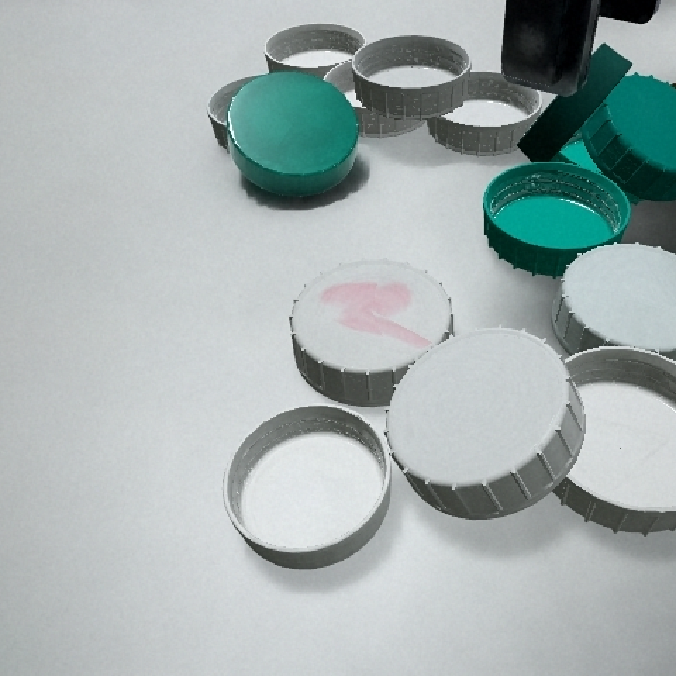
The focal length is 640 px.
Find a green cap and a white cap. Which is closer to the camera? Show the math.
Green cap: pixel (665, 134), depth ≈ 18.7 cm
White cap: pixel (472, 462), depth ≈ 11.7 cm
Comparison: 11.7 < 18.7
Answer: white cap
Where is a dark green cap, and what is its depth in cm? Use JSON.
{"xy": [561, 114], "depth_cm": 18.6}
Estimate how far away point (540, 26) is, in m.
0.150
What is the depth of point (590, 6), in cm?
14.8
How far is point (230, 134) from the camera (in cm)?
19.4
